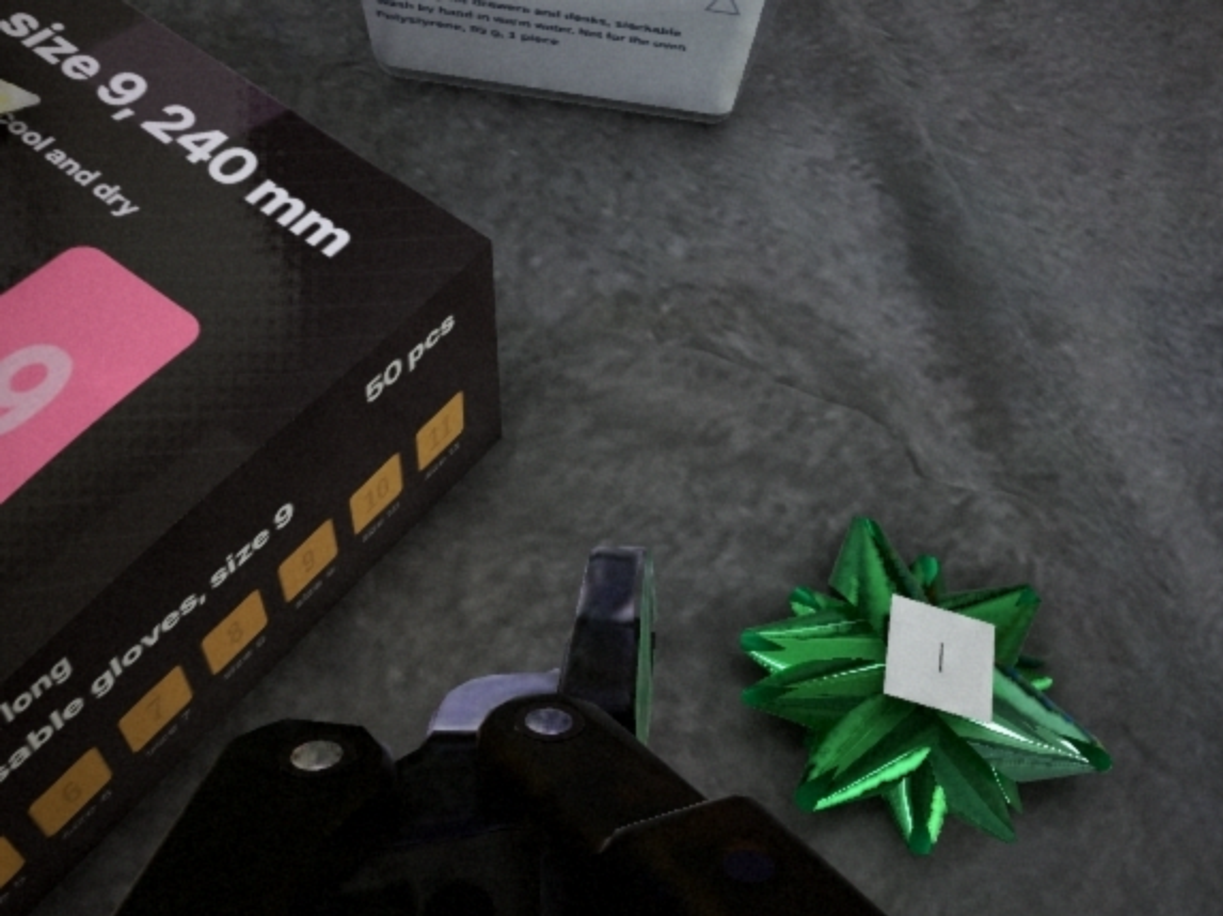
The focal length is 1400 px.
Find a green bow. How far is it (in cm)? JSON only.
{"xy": [916, 716], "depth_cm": 24.3}
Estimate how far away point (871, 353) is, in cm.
30.0
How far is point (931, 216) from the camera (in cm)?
32.1
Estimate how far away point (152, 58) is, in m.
0.234
